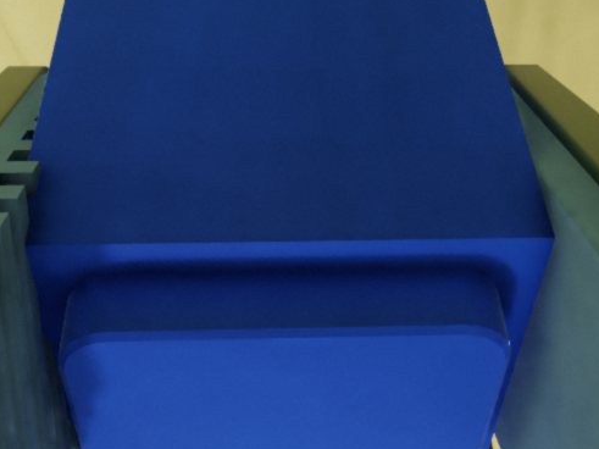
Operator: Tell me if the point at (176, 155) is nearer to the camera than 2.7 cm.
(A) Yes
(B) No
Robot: (B)
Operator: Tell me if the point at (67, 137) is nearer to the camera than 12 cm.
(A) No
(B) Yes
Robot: (B)
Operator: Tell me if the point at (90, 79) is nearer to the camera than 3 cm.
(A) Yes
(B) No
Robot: (B)
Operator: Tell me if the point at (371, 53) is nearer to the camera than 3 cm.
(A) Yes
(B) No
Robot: (B)
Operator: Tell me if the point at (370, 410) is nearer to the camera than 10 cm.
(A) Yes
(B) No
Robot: (A)
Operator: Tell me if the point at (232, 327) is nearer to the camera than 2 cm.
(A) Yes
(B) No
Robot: (B)
